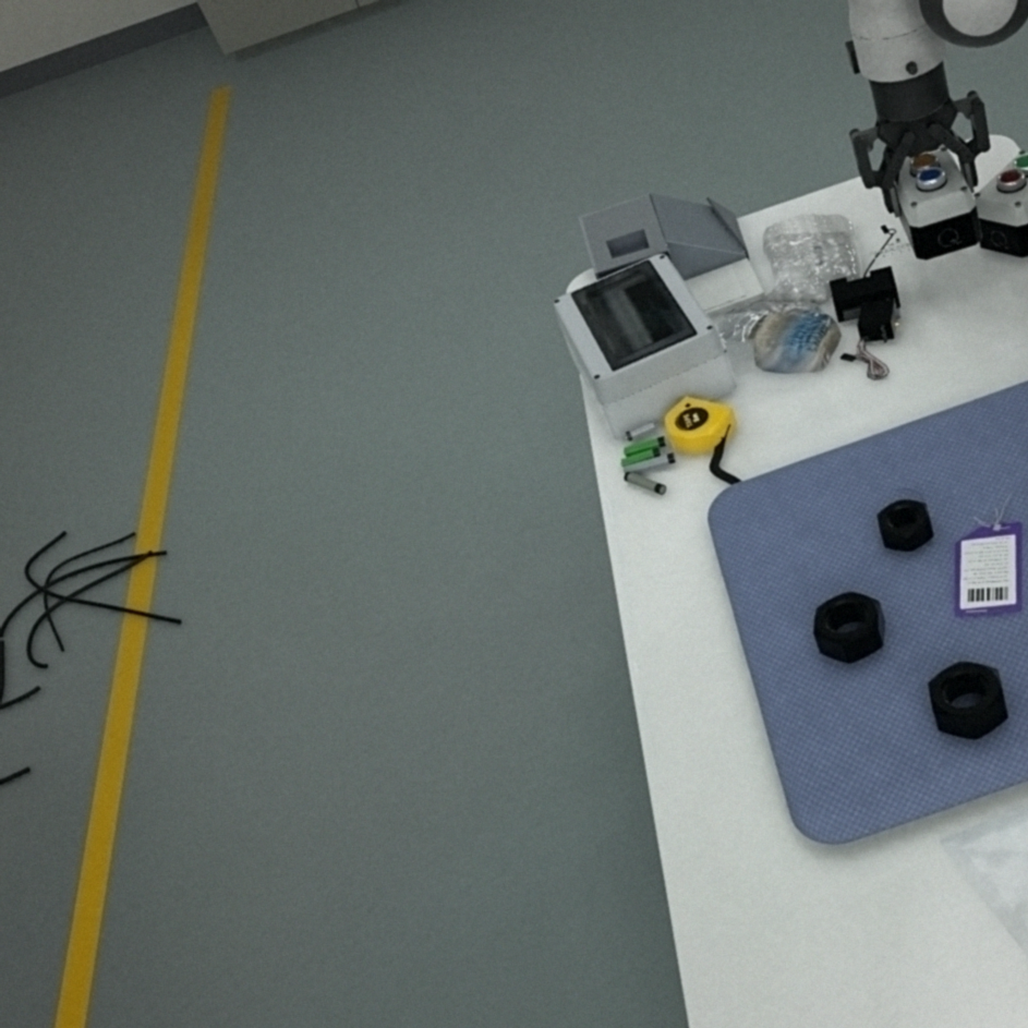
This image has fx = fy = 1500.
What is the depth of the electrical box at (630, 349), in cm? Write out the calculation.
Real size ≈ 15.2 cm
Edge pixels: (580, 372), (708, 316)
Apparent size = √((708 − 580)² + (372 − 316)²) = 140 px
Depth = focal length × real size ÷ apparent size = 1500 × 15.2 ÷ 140 = 162.9 cm
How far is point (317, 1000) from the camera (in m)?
2.060
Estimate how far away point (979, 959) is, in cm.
105.2
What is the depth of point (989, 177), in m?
1.767
